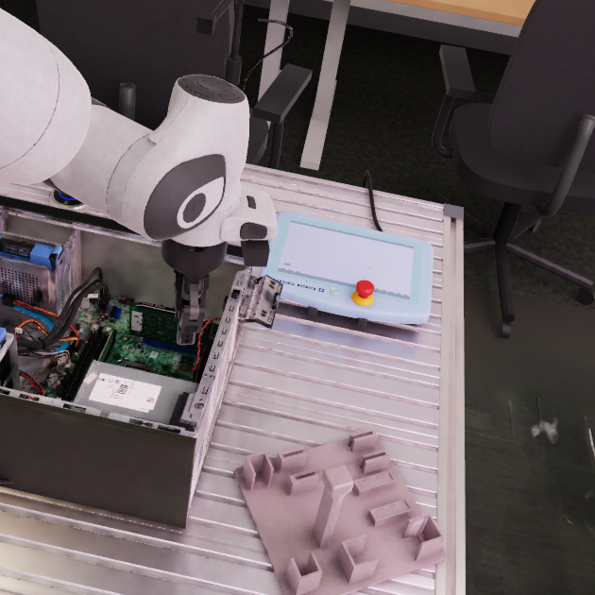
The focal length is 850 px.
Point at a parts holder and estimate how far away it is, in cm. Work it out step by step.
Position in the image: (374, 521)
Edges: (318, 446), (367, 587)
Span in the image = √((367 - 318)² + (587 - 446)²) = 149 px
Actual span ≈ 20.9 cm
Depth = focal length × actual span / span in the image = 850 × 20.9 / 149 = 119.2 cm
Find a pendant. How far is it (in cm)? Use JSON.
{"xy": [386, 276], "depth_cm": 145.3}
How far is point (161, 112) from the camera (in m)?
1.980
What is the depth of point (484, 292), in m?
2.697
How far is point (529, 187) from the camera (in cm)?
232.2
